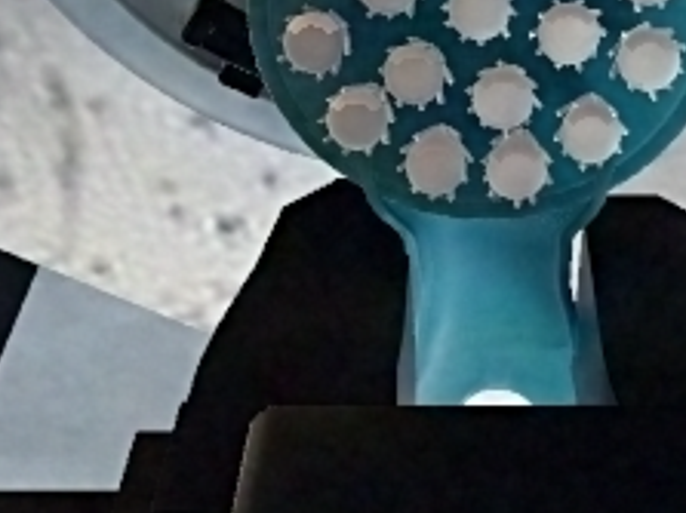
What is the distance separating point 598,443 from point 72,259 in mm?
170

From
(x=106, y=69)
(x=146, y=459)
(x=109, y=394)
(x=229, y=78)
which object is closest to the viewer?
(x=146, y=459)

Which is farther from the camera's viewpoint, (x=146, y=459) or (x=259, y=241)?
(x=259, y=241)

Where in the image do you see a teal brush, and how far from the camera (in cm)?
(382,23), 11.8 cm

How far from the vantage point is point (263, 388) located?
11.6 cm

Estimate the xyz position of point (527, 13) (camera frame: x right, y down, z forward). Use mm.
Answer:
(16, -20, 116)

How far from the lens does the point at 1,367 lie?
1.084 metres

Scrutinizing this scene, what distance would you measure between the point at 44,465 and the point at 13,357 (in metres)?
0.113

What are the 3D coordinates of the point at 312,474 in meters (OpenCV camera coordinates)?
(-0.002, 0.011, 0.074)

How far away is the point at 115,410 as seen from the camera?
1103 millimetres

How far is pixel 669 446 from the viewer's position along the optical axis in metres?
0.074

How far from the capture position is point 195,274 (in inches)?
9.21

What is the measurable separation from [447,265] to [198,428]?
0.037m

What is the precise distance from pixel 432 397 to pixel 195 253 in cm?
7.9

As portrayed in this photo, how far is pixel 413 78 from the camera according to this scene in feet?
0.351

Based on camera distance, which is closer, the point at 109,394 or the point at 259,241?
the point at 259,241

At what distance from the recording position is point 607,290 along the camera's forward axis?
123 mm

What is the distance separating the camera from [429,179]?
0.109 meters
